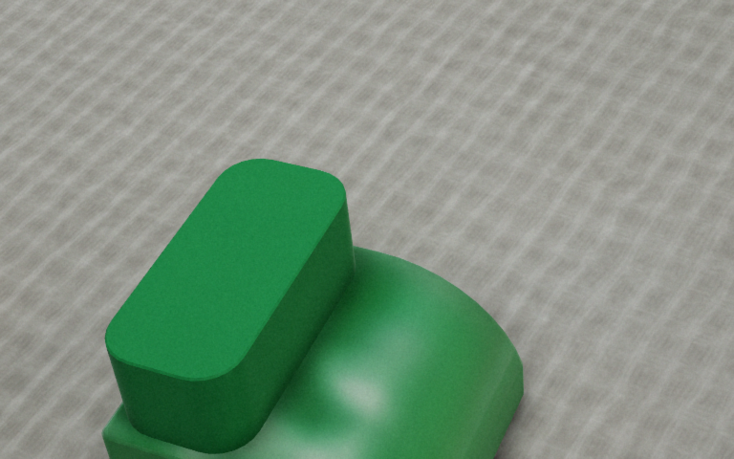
How far away does the spot at (645, 440) sit from the point where this was shot?
324 millimeters.
which one is more distant the spot at (554, 386) or the spot at (258, 150)
The spot at (258, 150).
The spot at (452, 444) — depth?
303 millimeters.
Looking at this photo, what's the depth of the spot at (707, 270)?
359 millimeters.
How far do you reckon the spot at (554, 386) is from the spot at (331, 167)?
96 millimeters.
How far off is the spot at (645, 440) from the spot at (452, 444)?
47 millimeters.
